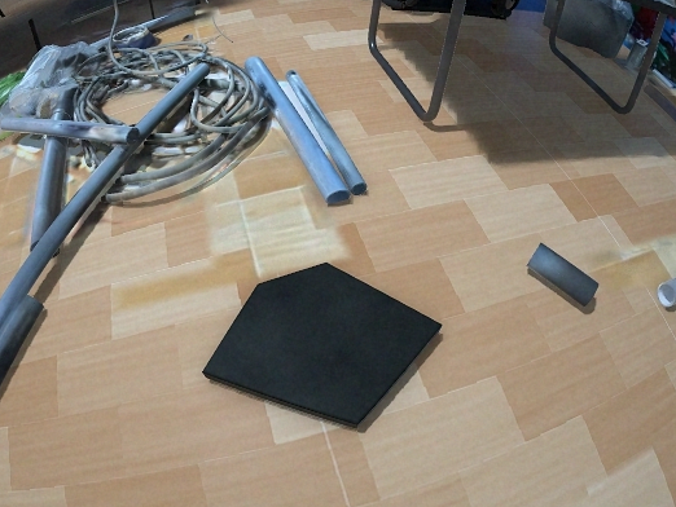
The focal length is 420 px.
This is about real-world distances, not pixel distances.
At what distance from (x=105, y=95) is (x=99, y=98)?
0.023m

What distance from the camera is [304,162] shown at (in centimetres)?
54.4

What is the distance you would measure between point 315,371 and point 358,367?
0.039m

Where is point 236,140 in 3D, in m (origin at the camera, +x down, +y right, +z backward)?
(-0.156, -0.137, -0.547)

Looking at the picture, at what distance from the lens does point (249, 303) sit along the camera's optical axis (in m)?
0.411

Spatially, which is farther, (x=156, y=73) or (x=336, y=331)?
(x=156, y=73)

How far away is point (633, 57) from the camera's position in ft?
2.735

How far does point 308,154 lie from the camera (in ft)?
1.771

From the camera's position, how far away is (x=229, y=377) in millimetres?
365

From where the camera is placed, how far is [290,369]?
0.371 m

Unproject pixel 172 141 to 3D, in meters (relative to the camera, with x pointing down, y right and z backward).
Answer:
(-0.166, -0.237, -0.562)

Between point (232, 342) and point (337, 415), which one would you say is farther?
point (232, 342)

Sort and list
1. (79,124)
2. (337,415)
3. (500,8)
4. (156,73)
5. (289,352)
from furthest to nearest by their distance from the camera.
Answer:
(500,8)
(156,73)
(79,124)
(289,352)
(337,415)

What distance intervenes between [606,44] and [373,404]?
1.062 meters

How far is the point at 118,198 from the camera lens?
1.667 feet

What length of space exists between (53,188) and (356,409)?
0.514 metres

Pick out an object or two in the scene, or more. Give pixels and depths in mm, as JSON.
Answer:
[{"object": "grey coiled hose", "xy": [223, 128], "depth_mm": 551}, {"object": "clear plastic bag", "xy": [52, 66], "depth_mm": 673}, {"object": "grey-blue pipe", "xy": [324, 177], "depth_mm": 514}, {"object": "thin grey pipe", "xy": [312, 106], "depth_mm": 612}]

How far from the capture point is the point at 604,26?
0.795m
